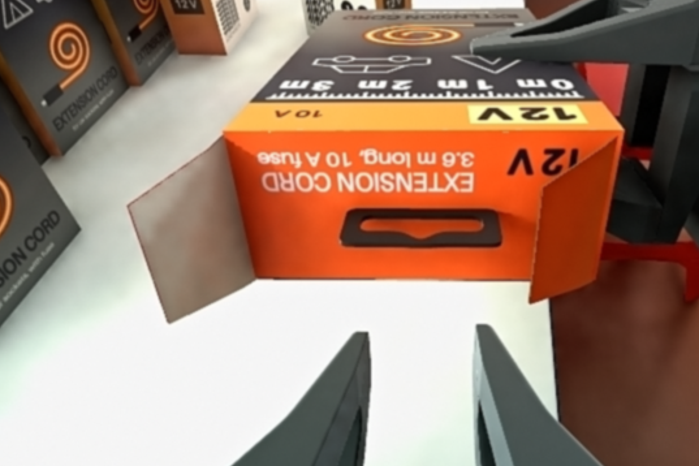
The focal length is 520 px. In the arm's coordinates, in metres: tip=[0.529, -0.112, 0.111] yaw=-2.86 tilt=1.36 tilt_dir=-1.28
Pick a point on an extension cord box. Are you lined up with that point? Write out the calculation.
Extension cord box: at (22, 37)
Where the gripper would land if lowered vertically: below the picture
Error right in the picture ~ -0.288 m
Error up in the picture ~ 0.273 m
Picture right, in the arm's axes = (cos(yaw), sin(yaw)) = (cos(-2.86), sin(-2.86)) = (-0.961, -0.278)
Picture up, in the arm's axes = (-sin(yaw), cos(yaw)) = (0.278, -0.961)
Move = error right * picture right + error up * picture up = -0.288 * (-0.961, -0.278) + 0.273 * (0.278, -0.961) = (0.353, -0.182) m
New position = tip + move = (0.529, -0.112) + (0.353, -0.182) = (0.882, -0.294) m
Length of the move = sqrt(0.353**2 + (-0.182)**2) = 0.397 m
Lined up (within 0.02 m)? 0.397 >= 0.02, so no
